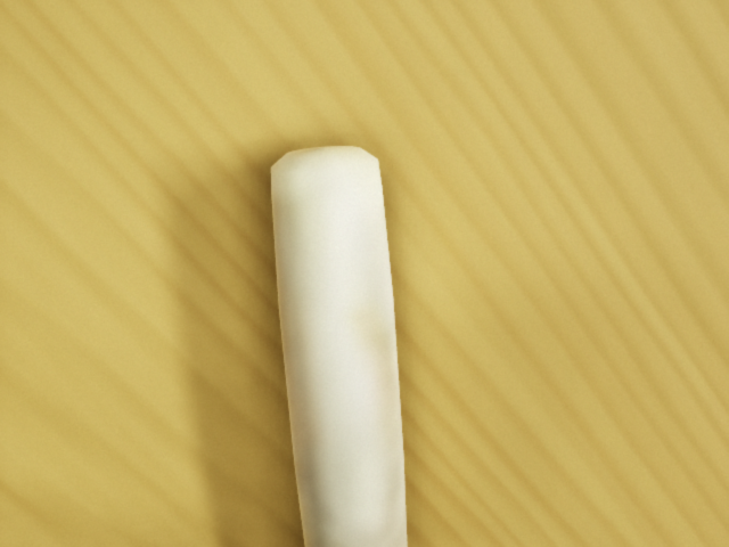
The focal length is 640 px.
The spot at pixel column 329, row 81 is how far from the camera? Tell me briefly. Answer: 8.6 centimetres from the camera.
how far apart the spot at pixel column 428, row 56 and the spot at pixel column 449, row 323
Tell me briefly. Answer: Just about 3.8 centimetres.
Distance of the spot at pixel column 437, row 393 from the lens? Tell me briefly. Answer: Estimated at 10.0 centimetres.
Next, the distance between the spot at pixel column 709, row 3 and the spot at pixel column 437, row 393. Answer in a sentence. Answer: It comes to 6.5 centimetres.
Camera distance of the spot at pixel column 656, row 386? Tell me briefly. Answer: 9.9 centimetres or so.
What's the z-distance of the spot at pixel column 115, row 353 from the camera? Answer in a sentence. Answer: I'd say 9.9 centimetres.
